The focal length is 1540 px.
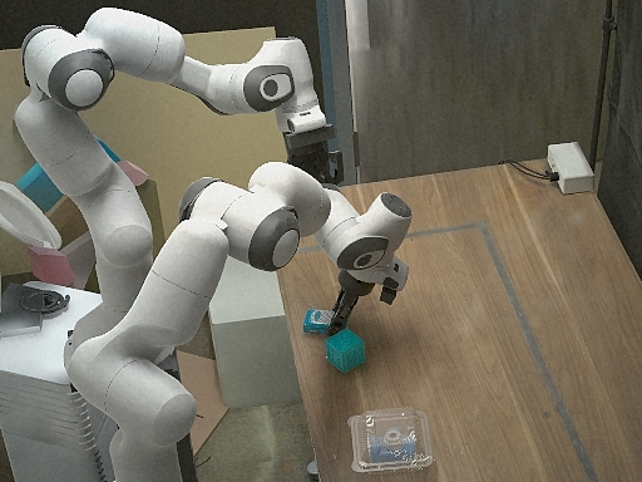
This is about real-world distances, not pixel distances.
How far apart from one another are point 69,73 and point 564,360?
43.78 inches

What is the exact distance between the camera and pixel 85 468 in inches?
142.59

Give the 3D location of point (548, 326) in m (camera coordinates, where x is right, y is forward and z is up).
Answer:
(0.457, 3.086, -0.173)

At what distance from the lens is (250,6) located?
14.683 feet

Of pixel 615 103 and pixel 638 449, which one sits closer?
pixel 638 449

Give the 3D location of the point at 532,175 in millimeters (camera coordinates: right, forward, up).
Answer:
(479, 3481, 149)

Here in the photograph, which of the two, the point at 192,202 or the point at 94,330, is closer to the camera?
the point at 192,202

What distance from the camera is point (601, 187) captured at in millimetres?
3672

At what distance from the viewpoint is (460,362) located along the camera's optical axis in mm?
3021

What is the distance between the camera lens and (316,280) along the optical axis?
326.0cm

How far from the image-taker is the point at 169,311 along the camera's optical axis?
2444 mm

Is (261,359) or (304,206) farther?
(261,359)

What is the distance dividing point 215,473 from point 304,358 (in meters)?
1.08

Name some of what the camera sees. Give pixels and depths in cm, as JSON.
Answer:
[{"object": "teal toy phone", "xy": [319, 324], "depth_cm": 309.9}, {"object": "clear plastic container", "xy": [395, 443], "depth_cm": 275.3}, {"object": "white power box", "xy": [572, 171], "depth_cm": 343.4}, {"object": "teal block", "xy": [352, 348], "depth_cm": 299.9}]

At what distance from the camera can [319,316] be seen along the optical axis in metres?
3.11

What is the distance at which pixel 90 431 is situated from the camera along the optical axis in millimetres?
3572

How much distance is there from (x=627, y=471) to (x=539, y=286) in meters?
0.55

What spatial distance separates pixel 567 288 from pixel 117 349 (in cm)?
109.6
